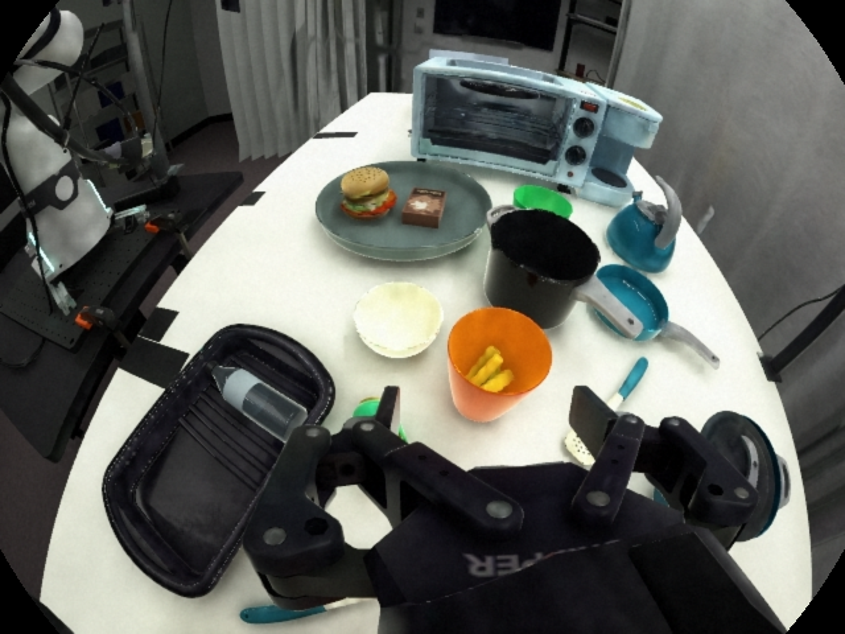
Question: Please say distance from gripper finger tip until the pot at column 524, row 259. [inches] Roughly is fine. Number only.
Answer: 11

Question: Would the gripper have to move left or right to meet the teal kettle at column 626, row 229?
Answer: right

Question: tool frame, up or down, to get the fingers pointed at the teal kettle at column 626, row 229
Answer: up

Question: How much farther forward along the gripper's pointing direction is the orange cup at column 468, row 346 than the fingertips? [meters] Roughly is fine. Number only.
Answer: 0.11

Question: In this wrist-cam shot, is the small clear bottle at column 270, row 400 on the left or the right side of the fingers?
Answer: left

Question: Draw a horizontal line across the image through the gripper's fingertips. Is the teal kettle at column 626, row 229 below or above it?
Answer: Above

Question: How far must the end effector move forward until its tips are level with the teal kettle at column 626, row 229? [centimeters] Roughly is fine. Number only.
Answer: 29

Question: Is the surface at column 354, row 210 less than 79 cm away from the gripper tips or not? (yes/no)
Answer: Yes

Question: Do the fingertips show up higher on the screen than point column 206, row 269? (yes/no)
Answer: No

